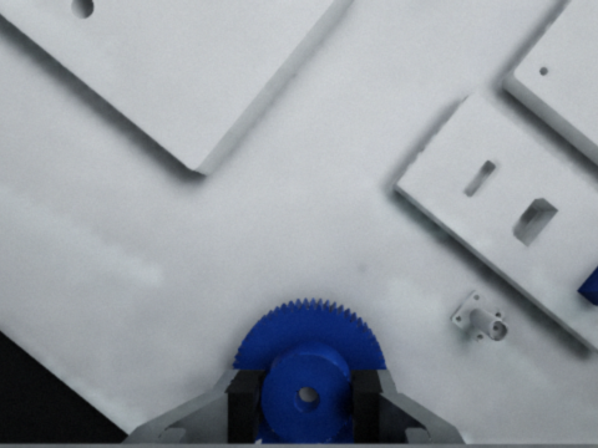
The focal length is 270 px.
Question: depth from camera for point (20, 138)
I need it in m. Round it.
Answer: Approximately 0.14 metres.

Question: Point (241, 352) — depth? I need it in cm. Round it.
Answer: Approximately 11 centimetres.

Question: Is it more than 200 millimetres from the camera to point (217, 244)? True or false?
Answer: False.

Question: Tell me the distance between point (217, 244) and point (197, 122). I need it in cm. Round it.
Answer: Approximately 5 centimetres.

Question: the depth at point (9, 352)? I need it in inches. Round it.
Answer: Approximately 6 inches.

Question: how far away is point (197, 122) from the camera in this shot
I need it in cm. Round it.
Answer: Approximately 11 centimetres.

